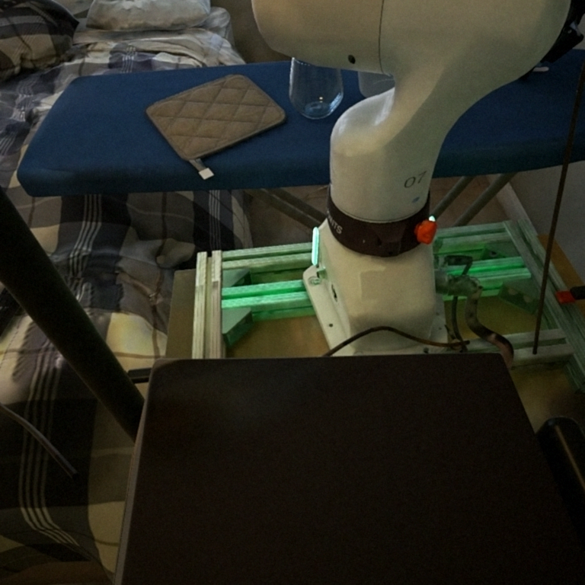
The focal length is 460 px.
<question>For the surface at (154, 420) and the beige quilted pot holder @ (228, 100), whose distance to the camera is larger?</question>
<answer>The beige quilted pot holder @ (228, 100).</answer>
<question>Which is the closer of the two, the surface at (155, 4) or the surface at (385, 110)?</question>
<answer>The surface at (385, 110).</answer>
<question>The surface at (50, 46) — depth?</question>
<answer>Approximately 143.4 centimeters.</answer>
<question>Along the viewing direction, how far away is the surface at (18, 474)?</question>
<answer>Approximately 64.1 centimeters.</answer>
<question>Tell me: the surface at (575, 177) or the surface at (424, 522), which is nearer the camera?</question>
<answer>The surface at (424, 522).</answer>
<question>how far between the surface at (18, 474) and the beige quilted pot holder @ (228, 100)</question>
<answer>Approximately 69.9 centimeters.</answer>
